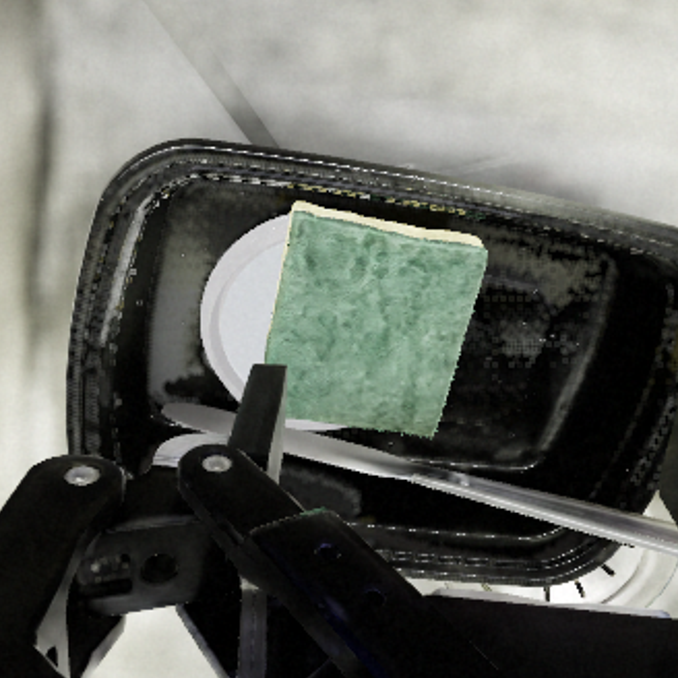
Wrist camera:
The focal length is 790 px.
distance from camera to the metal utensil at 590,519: 11.5 inches
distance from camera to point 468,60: 10.9 inches
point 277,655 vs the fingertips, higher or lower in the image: lower
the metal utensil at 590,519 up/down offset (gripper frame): 3.7 inches down
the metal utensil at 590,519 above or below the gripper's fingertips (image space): below
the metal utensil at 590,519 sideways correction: 2.5 inches to the right
